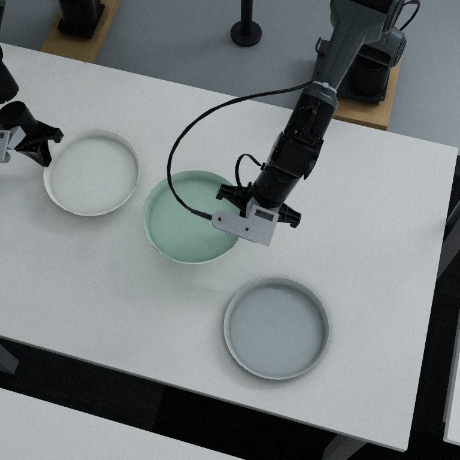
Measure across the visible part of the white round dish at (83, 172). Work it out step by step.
Physical size ≈ 18.0 cm
Edge pixels: (74, 213), (109, 130)
Apparent size = sqrt((109 - 74)^2 + (213 - 130)^2) = 90 px
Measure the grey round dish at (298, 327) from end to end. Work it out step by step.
Physical size ≈ 18.5 cm
Edge pixels: (223, 328), (329, 328)
Apparent size = 329 - 223 = 106 px
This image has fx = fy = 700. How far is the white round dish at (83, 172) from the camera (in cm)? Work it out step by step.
Depth = focal length * physical size / apparent size = 700 * 18.0 / 90 = 140.0 cm
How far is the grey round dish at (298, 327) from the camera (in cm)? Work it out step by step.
Depth = focal length * physical size / apparent size = 700 * 18.5 / 106 = 122.2 cm
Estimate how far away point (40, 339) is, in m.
1.231
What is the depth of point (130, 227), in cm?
132.0
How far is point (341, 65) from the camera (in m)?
1.014
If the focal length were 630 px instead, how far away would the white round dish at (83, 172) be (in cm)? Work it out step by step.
Depth = focal length * physical size / apparent size = 630 * 18.0 / 90 = 126.0 cm
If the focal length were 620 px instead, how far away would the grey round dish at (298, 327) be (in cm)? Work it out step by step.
Depth = focal length * physical size / apparent size = 620 * 18.5 / 106 = 108.2 cm
